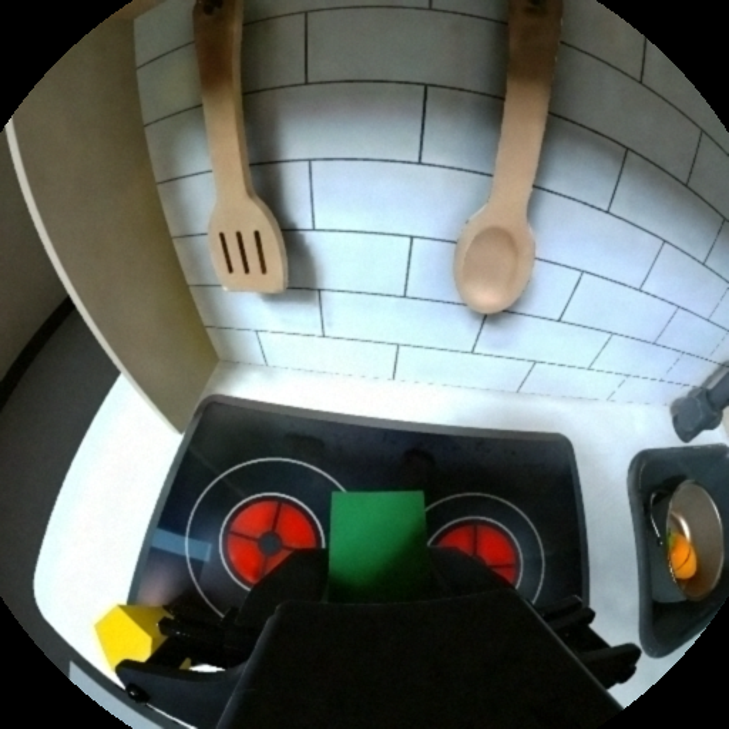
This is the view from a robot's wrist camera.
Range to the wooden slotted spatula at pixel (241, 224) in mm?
116 mm
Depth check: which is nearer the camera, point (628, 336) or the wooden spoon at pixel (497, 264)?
the wooden spoon at pixel (497, 264)
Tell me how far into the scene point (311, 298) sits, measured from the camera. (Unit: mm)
171 mm
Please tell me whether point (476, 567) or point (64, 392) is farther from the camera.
point (64, 392)
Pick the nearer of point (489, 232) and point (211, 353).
point (489, 232)
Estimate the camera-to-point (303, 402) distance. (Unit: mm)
203 mm
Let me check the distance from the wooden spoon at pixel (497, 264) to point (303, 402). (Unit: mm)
150 mm
